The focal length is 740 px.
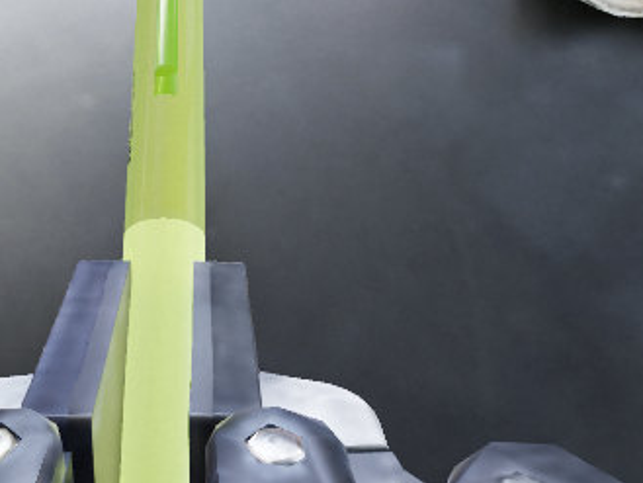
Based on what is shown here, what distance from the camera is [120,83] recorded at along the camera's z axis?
22.2cm

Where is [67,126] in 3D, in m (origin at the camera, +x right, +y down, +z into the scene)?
(-0.075, -0.034, 0.211)

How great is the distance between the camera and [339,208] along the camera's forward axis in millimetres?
211

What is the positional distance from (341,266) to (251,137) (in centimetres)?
4.9

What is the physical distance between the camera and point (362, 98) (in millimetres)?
232

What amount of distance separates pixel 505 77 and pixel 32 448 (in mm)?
215

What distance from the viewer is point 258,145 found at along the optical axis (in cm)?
21.7

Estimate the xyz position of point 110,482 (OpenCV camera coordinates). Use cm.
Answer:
(-2.3, 2.6, 8.0)

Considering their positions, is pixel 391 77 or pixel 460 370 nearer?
pixel 460 370

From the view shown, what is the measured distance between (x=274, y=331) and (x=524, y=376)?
6.2 cm

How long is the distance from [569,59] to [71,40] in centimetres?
16.1

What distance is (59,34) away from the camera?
22.8 cm

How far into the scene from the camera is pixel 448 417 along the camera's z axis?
0.186m

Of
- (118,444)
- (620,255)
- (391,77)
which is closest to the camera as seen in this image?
(118,444)

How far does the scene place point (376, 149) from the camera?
8.77 inches

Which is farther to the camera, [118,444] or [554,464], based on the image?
[118,444]

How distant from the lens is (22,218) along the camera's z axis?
0.194 m

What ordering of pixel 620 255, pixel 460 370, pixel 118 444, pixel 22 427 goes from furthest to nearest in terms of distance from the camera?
pixel 620 255 > pixel 460 370 > pixel 118 444 > pixel 22 427

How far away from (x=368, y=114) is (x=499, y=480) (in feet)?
0.584

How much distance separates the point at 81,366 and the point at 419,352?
129mm

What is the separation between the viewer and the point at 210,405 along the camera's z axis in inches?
2.76

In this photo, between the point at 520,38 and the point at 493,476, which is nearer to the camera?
the point at 493,476

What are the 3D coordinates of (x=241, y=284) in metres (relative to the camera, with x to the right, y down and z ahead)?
(-0.010, 0.006, 0.095)
